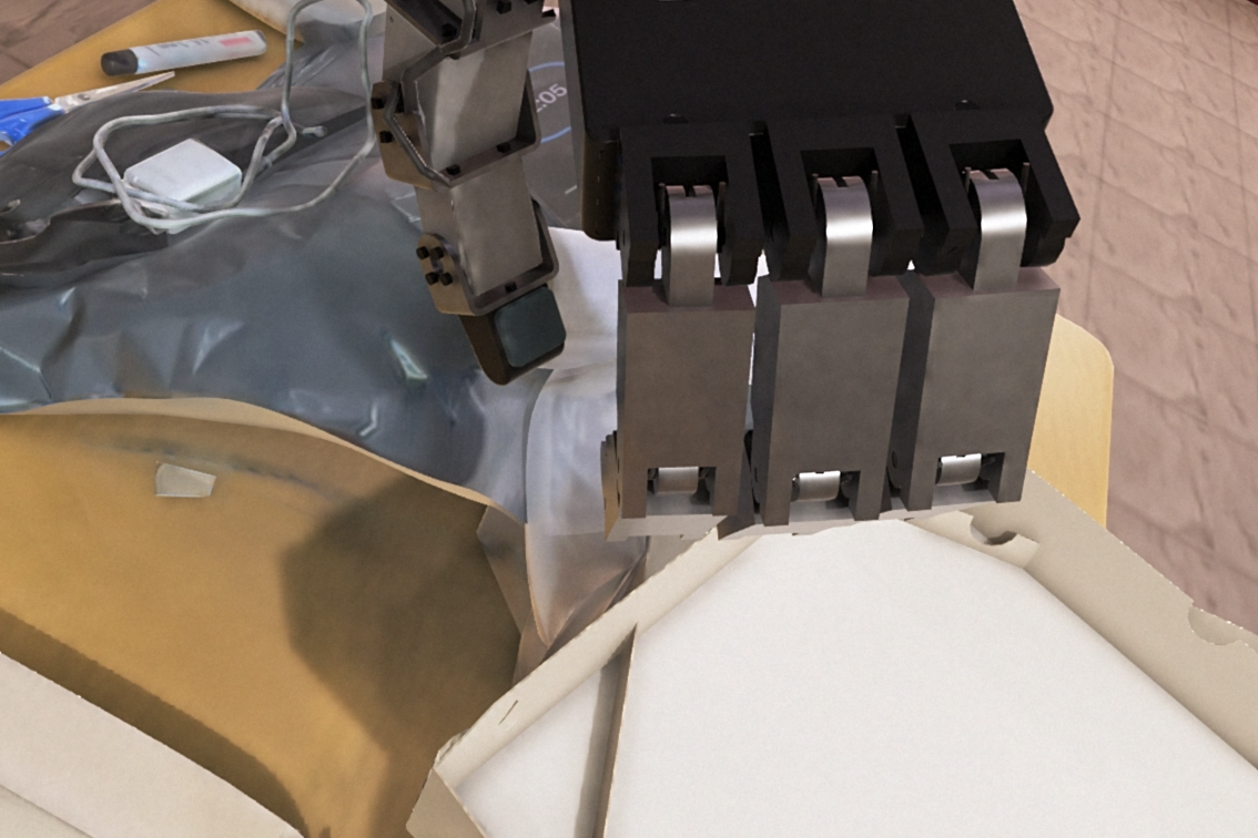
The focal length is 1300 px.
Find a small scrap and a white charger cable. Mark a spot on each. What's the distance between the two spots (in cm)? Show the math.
Small scrap: at (186, 487), depth ≈ 64.0 cm
White charger cable: at (217, 213), depth ≈ 63.1 cm
Difference in the image plane ≈ 13.5 cm
Depth difference = 64.0 − 63.1 = 0.9 cm
Straight-line distance = √(difference in the image plane² + depth difference²) = √(13.5² + 0.9²) = 13.5 cm
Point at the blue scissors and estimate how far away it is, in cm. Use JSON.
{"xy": [17, 120], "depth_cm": 77.5}
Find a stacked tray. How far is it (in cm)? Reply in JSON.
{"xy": [602, 819], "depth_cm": 43.5}
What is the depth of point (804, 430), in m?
0.281
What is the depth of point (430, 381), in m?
0.571
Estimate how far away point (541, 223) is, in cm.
39.0
